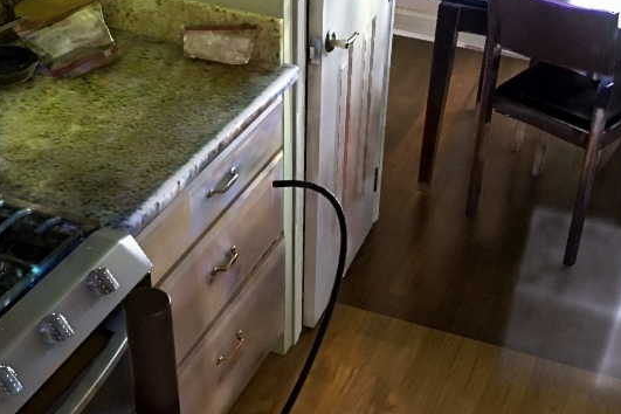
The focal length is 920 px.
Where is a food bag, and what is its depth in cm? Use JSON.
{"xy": [89, 50], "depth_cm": 201.8}
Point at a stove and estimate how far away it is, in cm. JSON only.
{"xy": [35, 209], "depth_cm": 156.6}
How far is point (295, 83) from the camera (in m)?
2.20
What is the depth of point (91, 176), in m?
1.70
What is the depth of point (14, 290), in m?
1.38
